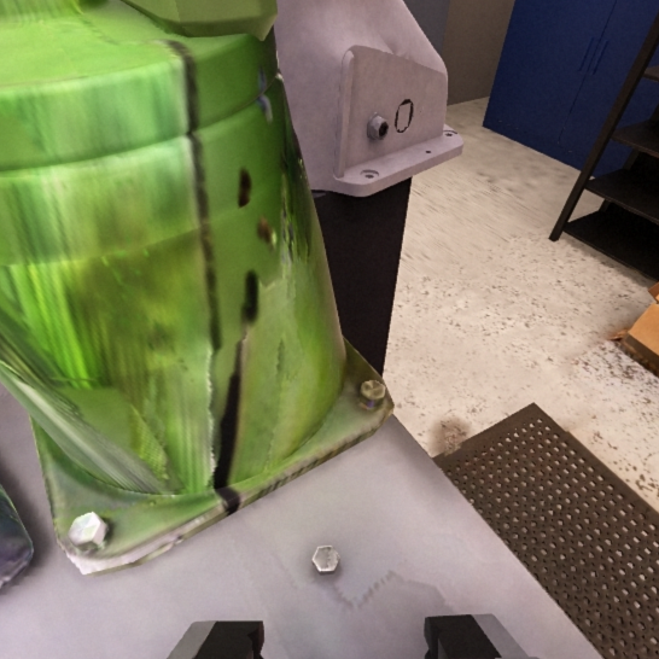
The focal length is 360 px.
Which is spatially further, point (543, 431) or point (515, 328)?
point (515, 328)

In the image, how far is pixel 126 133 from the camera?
0.281 ft

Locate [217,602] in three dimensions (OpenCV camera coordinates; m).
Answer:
(-0.042, 0.104, 0.111)

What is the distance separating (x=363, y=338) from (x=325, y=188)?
7.94 inches

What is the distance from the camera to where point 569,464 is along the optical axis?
106.3 centimetres

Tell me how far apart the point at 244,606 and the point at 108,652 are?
48 millimetres

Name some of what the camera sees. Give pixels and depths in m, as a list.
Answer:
- green machine (112, 292): 0.094 m

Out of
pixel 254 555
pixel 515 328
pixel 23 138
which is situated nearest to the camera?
pixel 23 138

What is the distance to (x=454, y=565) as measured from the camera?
0.12 meters

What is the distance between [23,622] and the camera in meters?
0.11

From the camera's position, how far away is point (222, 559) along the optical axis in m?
0.12

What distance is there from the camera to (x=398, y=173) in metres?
0.38

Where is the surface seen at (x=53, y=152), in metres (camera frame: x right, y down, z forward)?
(-0.050, -0.028, 0.082)

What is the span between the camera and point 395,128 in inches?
15.20

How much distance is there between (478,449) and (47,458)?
3.990 feet

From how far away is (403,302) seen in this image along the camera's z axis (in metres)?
1.74

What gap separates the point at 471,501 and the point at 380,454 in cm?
104.9

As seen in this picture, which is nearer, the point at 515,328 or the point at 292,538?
the point at 292,538
